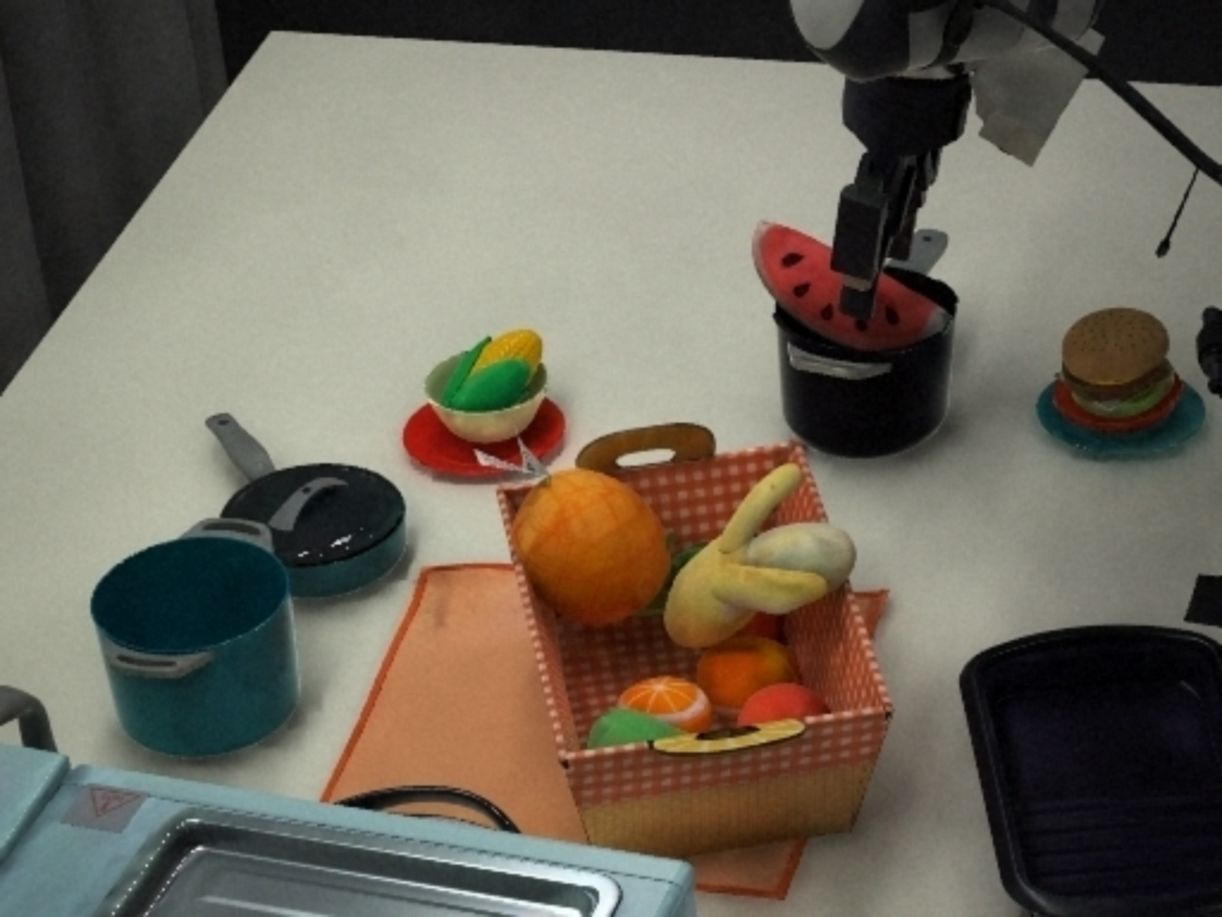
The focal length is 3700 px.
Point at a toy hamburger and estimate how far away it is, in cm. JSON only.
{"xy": [1120, 342], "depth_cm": 228.8}
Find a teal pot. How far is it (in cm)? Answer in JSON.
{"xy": [235, 660], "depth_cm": 208.0}
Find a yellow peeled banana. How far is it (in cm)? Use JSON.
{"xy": [721, 583], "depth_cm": 204.4}
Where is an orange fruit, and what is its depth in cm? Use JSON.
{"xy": [593, 545], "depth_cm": 206.6}
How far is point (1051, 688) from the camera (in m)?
2.105
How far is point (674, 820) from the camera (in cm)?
198.5
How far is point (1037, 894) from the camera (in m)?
1.916
